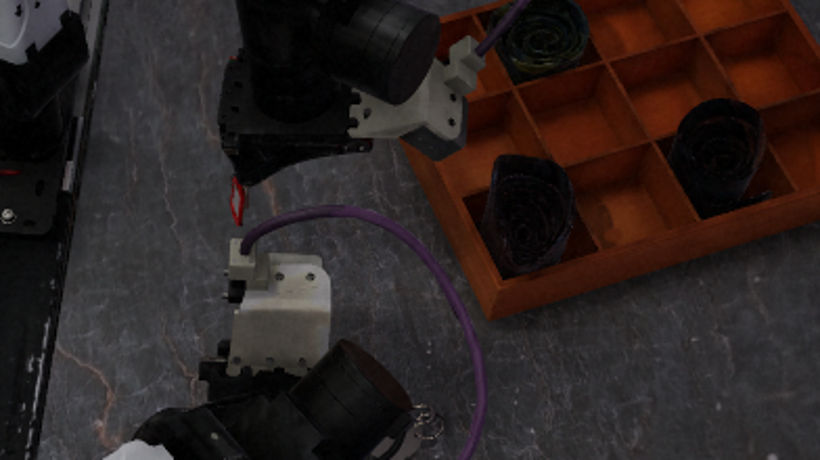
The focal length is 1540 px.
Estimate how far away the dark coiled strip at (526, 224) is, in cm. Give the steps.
Physical size ≈ 9.6 cm
Endpoints: (515, 277), (541, 159)
Apparent size = √((541 − 515)² + (277 − 159)²) = 121 px
Depth = focal length × physical size ÷ apparent size = 1540 × 9.6 ÷ 121 = 122.2 cm
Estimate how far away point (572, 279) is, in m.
1.196
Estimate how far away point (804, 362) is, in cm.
119.7
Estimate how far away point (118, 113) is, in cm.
131.1
